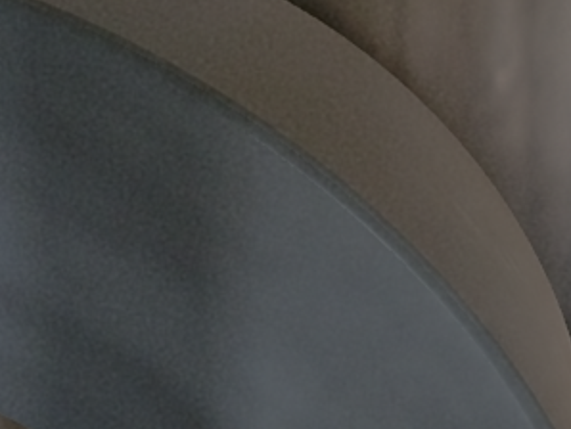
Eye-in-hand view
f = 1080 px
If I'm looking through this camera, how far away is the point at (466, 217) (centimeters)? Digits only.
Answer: 9.4
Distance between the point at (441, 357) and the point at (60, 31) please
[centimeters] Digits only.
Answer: 3.4
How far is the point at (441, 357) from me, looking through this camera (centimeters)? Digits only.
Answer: 7.5
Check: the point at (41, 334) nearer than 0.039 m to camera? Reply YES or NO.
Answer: NO
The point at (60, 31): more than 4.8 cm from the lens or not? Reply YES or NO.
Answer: YES
